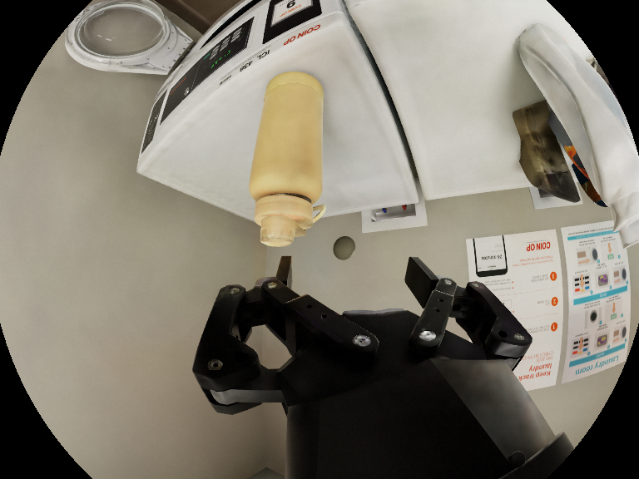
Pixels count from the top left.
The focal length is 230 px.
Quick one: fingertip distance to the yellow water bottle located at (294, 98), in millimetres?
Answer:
231mm
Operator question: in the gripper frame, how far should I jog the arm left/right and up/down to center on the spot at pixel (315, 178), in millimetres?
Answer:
24mm to the left, then 55mm up
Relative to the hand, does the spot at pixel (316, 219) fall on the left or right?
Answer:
left
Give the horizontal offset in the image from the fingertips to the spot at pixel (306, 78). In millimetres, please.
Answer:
36mm to the left
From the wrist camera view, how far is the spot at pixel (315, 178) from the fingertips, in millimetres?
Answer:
119mm
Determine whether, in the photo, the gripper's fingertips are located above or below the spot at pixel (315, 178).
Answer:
below
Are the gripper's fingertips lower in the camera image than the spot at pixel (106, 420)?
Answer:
no
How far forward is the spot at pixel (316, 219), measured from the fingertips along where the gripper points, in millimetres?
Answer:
138mm
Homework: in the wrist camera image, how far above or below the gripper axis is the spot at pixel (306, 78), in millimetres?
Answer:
205mm up
